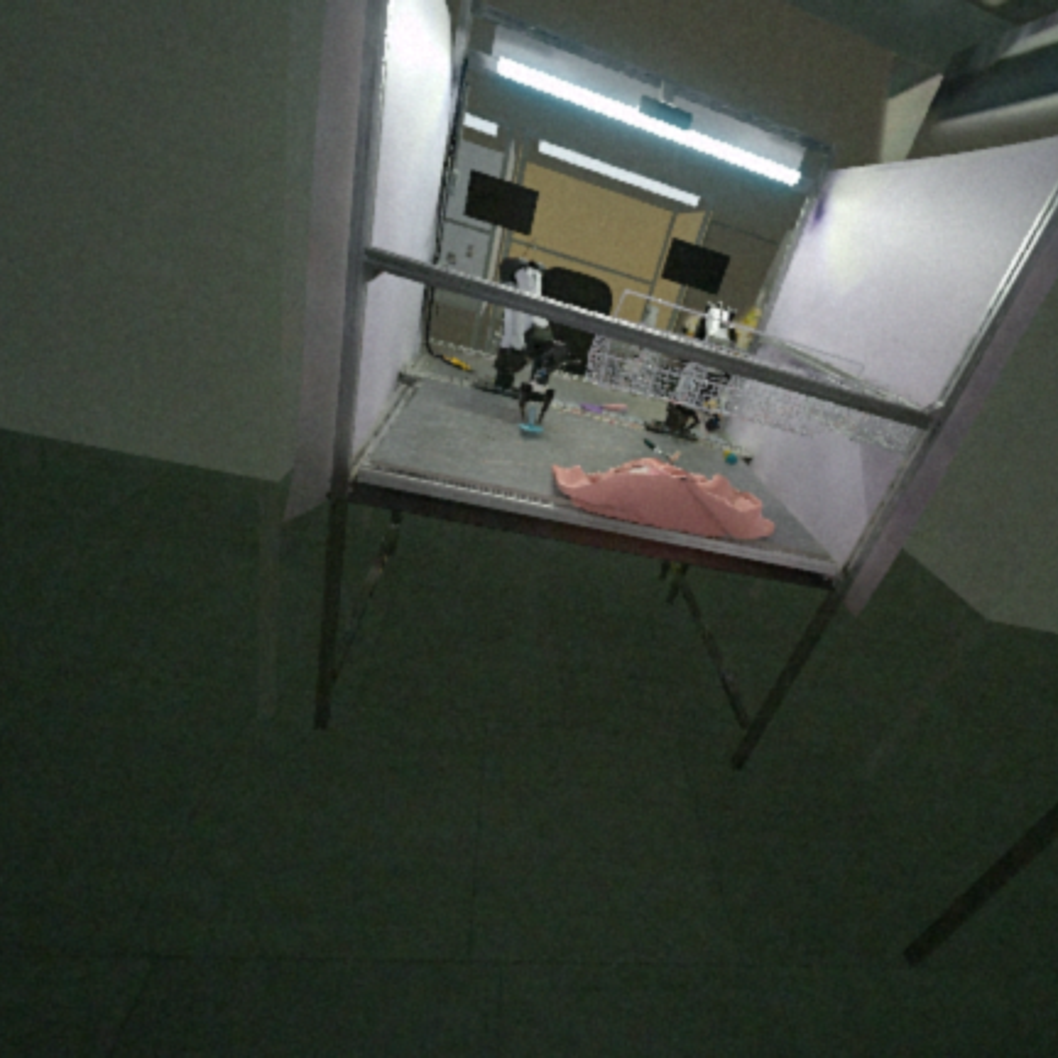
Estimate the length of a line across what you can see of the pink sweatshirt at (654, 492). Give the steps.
Real span ≈ 49.7 cm
Edge pixels: (551, 469), (761, 516)
Apparent span = √((761 − 551)² + (516 − 469)²) = 215 px
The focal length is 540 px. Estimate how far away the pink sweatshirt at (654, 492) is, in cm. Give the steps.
Depth = focal length × real span ÷ apparent span = 540 × 49.7 ÷ 215 = 124.8 cm
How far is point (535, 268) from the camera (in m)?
1.649
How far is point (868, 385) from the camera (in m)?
1.398
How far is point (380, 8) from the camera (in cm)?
76.6
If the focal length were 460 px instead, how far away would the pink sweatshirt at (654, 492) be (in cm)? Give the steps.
Depth = focal length × real span ÷ apparent span = 460 × 49.7 ÷ 215 = 106.3 cm
